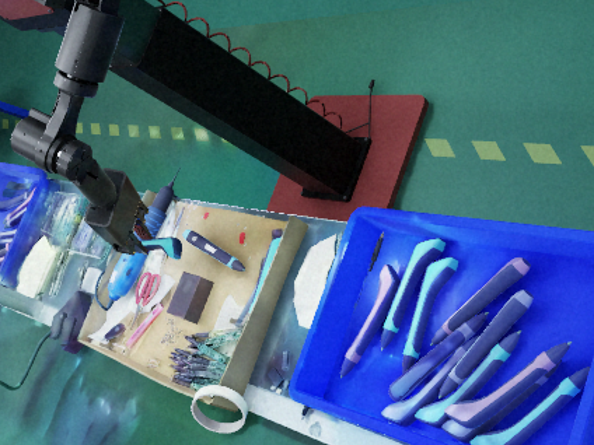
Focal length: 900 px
<question>Work out how far the red handled scissors at (x=150, y=280) is from the camera's viewpoint. Answer in m.</question>
<answer>1.72 m</answer>
<question>I want to know how far the brown cardboard tray at (x=241, y=365) is from the camera. Answer in m.</question>
<answer>1.43 m</answer>
<question>Say the depth of the light blue pen at (x=436, y=276). Answer in m.</question>
<answer>1.24 m</answer>
<question>Is the purple pen at (x=510, y=316) or is the spot at pixel (x=290, y=3) the farther one from the camera?</question>
<answer>The spot at pixel (x=290, y=3)</answer>
<question>From this vantage point, how far off is the spot at pixel (x=262, y=189)? Answer in m.</question>
<answer>2.81 m</answer>
<question>What's the range from the camera to the spot at pixel (x=315, y=256)? Answer in m.</question>
<answer>1.44 m</answer>
<question>Depth to the spot at pixel (x=115, y=239), please. Answer in m.</question>
<answer>1.44 m</answer>
<question>What is the depth value of the spot at pixel (x=412, y=73)? Answer in m.</question>
<answer>2.55 m</answer>
